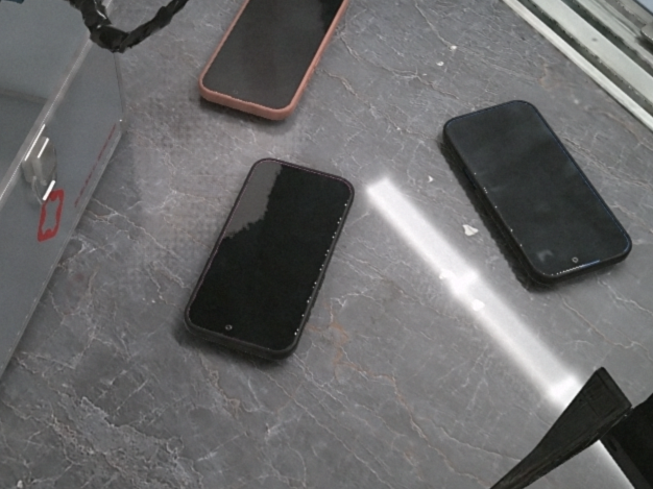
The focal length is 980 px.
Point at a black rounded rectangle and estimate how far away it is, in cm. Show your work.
Position in the image: (221, 340)
Edges: (218, 237), (325, 278)
Size in the image = √((325 - 218)² + (278 - 237)²) = 115 px
Physical size ≈ 7.7 cm
Depth = focal length · physical size / size in the image = 980 · 7.7 / 115 = 65.6 cm
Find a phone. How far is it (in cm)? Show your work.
Position in the image: (267, 252)
Edges: (223, 235), (320, 272)
Size in the image = √((320 - 223)² + (272 - 235)²) = 104 px
Physical size ≈ 7.0 cm
Depth = focal length · physical size / size in the image = 980 · 7.0 / 104 = 66.0 cm
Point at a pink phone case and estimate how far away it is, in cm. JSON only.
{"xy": [243, 105], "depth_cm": 71.5}
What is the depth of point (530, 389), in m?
0.61
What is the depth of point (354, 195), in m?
0.67
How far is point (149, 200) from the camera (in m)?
0.68
